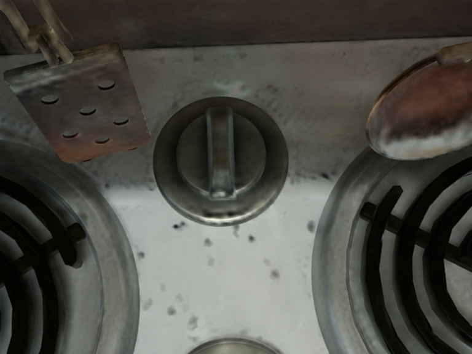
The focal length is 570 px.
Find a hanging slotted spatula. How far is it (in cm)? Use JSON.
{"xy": [71, 86], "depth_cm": 13.7}
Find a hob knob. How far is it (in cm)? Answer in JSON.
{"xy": [218, 152], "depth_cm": 20.7}
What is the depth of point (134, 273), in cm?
21.3
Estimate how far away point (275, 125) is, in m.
0.23
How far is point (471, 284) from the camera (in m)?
0.21
